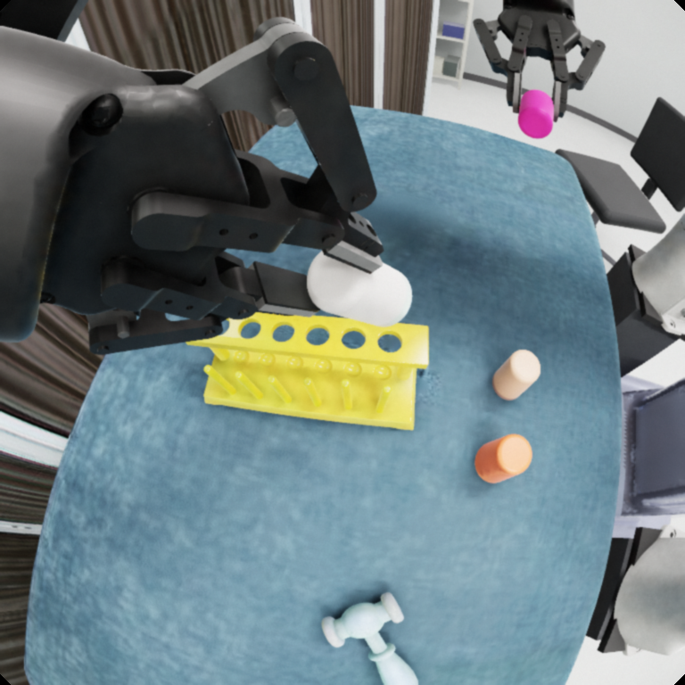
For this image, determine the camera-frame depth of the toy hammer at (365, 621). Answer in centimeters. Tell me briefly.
Roughly 21.9 cm from the viewpoint.
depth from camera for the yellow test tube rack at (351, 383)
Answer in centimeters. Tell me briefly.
34.2 cm or so.
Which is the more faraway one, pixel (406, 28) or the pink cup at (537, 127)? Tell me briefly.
The more distant is pixel (406, 28).
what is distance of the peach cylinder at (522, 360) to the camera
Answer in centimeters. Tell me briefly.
30.2 cm.
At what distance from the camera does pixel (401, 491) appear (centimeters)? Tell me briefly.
Pixel (401, 491) sits about 30.4 cm away.
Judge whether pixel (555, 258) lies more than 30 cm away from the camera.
Yes.
